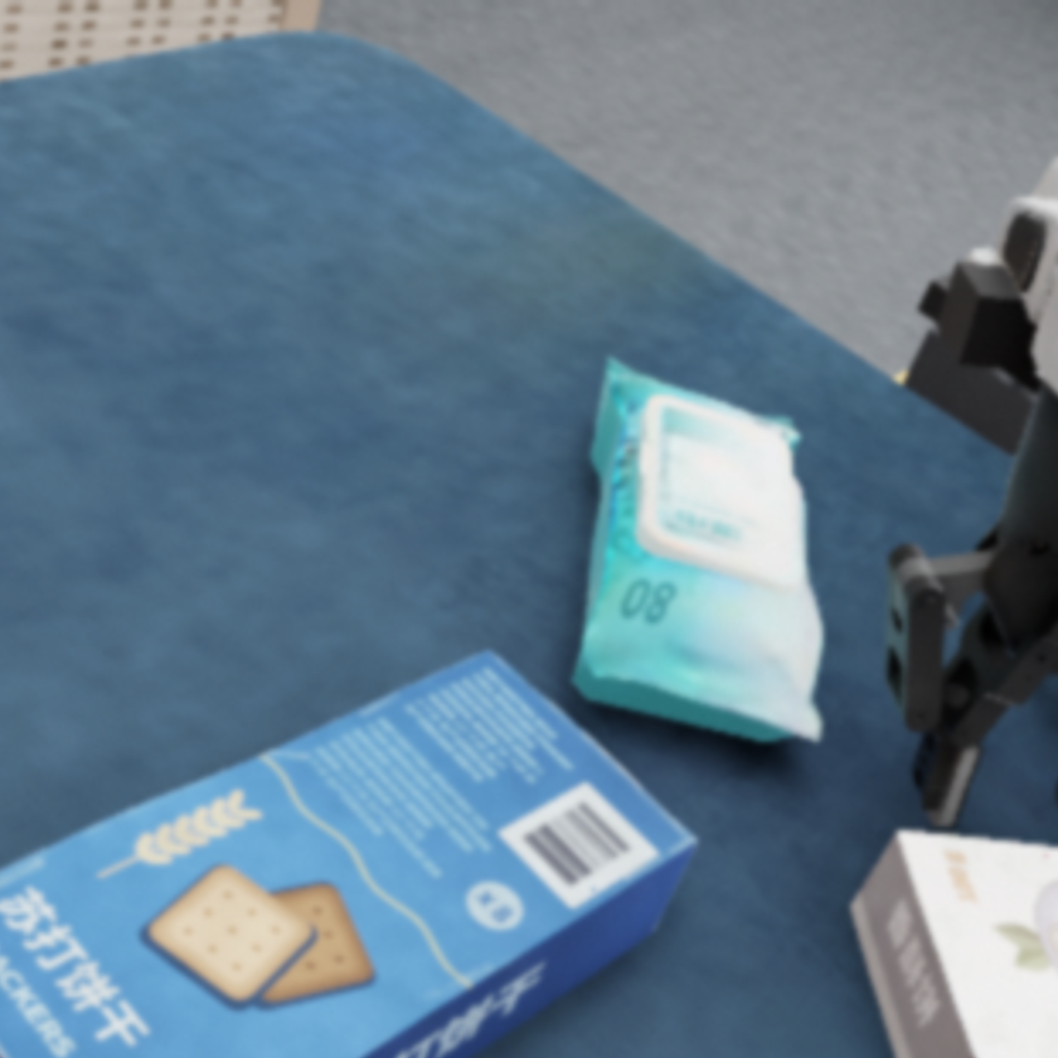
- What distance separates the blue cookie box at [222, 933] from the camera?
- The camera is 48.4 centimetres from the blue cookie box at [222, 933].
- What depth would a depth sensor at the camera report for the teal wet wipes pack?
- It's roughly 66.9 centimetres from the lens.
- Determine whether the teal wet wipes pack is wider than 15 centimetres.
- No.
